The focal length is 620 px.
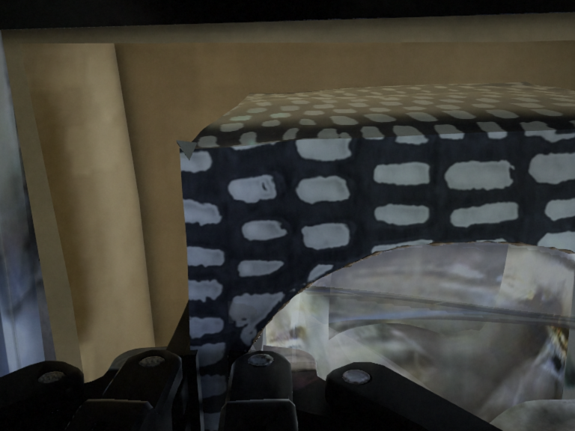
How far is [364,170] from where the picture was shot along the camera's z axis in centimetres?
12.1

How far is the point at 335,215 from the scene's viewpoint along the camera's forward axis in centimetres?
12.3

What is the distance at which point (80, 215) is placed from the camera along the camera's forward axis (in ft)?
0.92

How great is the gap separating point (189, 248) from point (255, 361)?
0.088 feet

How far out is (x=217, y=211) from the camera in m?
0.12

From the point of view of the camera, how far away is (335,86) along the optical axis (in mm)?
365

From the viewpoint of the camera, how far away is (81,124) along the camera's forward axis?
0.29 m

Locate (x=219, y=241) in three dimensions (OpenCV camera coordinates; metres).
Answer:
(-0.014, 0.005, 0.127)

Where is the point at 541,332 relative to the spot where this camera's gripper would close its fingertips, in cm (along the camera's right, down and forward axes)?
(8.6, 0.0, 0.1)

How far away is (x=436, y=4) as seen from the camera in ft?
0.72

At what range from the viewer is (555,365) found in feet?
0.59

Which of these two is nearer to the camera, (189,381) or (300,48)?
(189,381)

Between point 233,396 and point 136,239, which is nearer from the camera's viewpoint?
point 233,396

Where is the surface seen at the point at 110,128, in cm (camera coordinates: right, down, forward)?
(-9.7, -4.8, 33.7)

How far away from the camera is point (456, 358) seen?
15.6cm

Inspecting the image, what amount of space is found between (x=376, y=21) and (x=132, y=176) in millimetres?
201

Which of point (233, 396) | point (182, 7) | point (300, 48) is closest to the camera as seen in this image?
point (233, 396)

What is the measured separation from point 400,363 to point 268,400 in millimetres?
69

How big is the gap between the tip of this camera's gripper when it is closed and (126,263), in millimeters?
199

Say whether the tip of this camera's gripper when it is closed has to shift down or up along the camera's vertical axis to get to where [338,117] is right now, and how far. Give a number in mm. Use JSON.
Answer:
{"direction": "up", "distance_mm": 54}

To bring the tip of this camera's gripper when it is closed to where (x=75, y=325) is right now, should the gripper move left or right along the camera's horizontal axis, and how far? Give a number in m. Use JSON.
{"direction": "left", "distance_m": 0.076}

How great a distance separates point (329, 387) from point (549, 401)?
61 millimetres

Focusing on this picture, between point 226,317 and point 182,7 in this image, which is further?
point 182,7

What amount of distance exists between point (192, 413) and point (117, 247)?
0.714 feet

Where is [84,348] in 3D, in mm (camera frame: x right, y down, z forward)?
(-92, 60, 278)

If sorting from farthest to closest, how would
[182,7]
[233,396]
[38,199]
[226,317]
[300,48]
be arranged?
1. [300,48]
2. [38,199]
3. [182,7]
4. [226,317]
5. [233,396]

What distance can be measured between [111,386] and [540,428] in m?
0.10
